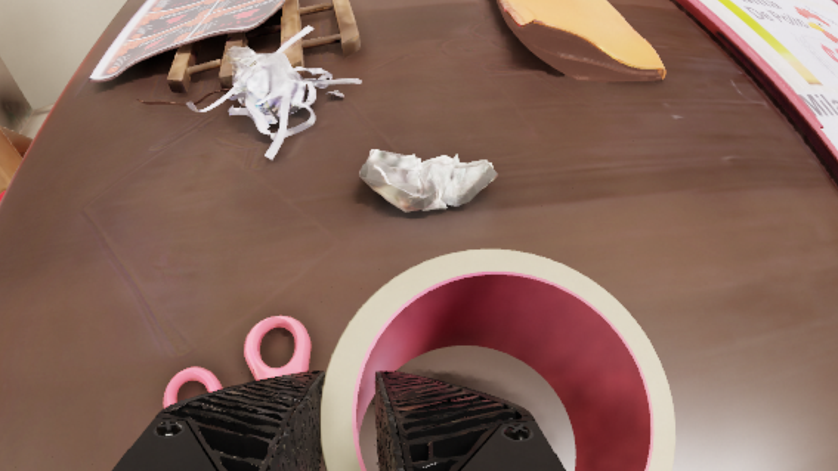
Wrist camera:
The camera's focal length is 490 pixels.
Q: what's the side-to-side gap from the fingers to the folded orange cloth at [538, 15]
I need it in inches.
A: 6 in right
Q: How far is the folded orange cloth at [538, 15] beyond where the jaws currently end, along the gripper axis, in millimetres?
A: 259 mm
